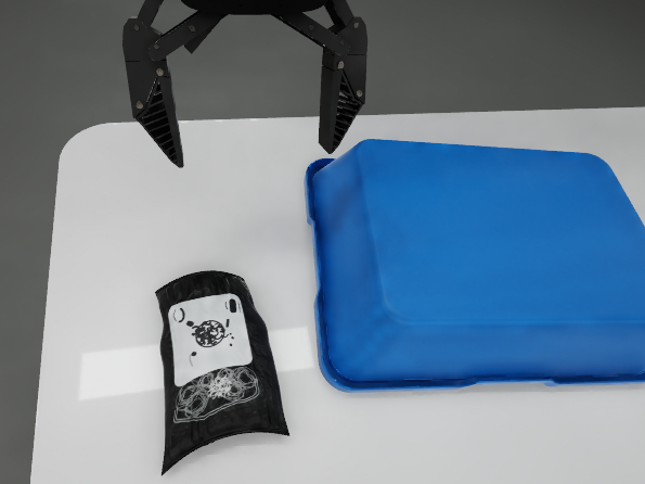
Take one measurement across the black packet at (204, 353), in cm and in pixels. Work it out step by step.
Real span ≈ 12.7 cm
Opposite edges: (188, 273), (222, 438)
Span in pixels = √((222 − 188)² + (438 − 273)²) = 168 px
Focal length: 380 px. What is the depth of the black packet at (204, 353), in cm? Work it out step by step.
Distance = focal length × real span / span in pixels = 380 × 12.7 / 168 = 28.7 cm
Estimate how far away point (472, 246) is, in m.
0.30
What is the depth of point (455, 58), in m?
1.85
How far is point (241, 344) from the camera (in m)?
0.29
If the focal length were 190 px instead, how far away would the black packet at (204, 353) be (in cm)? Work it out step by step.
Distance = focal length × real span / span in pixels = 190 × 12.7 / 168 = 14.4 cm
